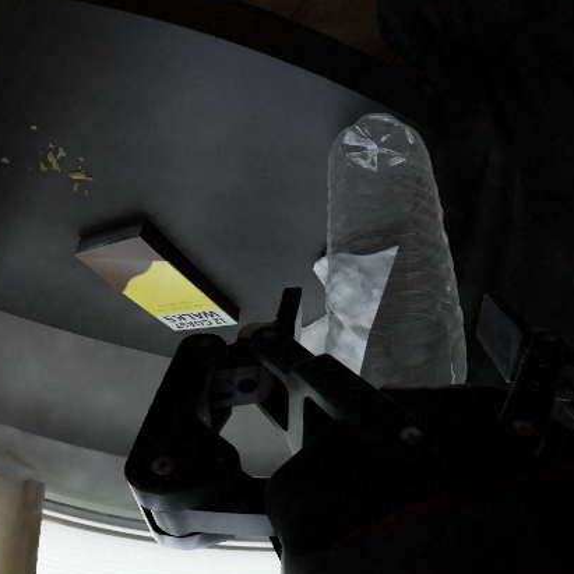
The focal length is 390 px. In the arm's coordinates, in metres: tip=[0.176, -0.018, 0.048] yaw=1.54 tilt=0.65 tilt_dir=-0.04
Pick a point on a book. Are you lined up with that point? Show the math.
Book: pixel (134, 250)
Going straight down, the gripper lands at: (376, 142)
Error right in the image ~ -0.189 m
Error up in the image ~ -0.103 m
Image right, in the arm's axes = (cos(yaw), sin(yaw)) = (cos(1.54), sin(1.54)) = (0.031, 1.000)
Image up, in the arm's axes = (-sin(yaw), cos(yaw)) = (-1.000, 0.031)
Move = error right * image right + error up * image up = -0.189 * (0.031, 1.000) + (-0.103) * (-1.000, 0.031) = (0.097, -0.192) m
New position = tip + move = (0.176, -0.018) + (0.097, -0.192) = (0.273, -0.210) m
Length of the move = sqrt(0.097**2 + (-0.192)**2) = 0.215 m
Lined up (within 0.02 m)? 0.215 >= 0.02, so no
